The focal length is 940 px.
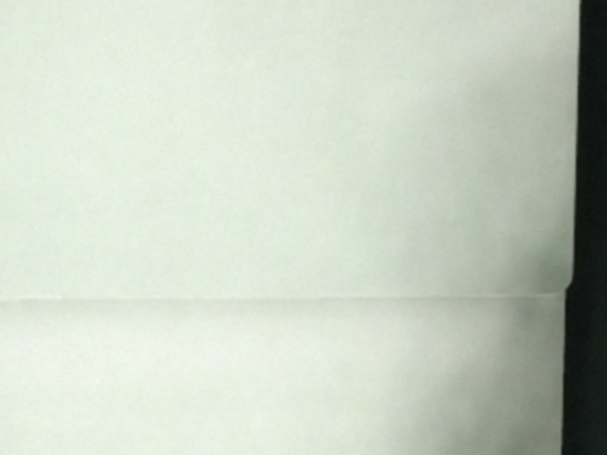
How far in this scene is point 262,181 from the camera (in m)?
0.139

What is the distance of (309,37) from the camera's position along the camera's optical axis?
134mm

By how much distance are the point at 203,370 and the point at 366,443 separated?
0.098 feet

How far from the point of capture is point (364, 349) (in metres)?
0.157

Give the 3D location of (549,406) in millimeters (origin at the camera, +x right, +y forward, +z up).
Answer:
(41, 158, -30)

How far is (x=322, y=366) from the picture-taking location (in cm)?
15.8

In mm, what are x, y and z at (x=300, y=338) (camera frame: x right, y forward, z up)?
(0, 157, -18)

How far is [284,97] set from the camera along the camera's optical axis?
0.446 ft

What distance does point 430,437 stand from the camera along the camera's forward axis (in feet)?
0.524

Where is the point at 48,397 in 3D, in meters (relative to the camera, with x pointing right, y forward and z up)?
(-0.042, 0.161, -0.028)

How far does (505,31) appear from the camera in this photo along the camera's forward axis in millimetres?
133

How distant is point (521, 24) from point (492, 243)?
3.2cm

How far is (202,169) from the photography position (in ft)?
0.455

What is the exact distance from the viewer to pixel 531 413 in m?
0.158
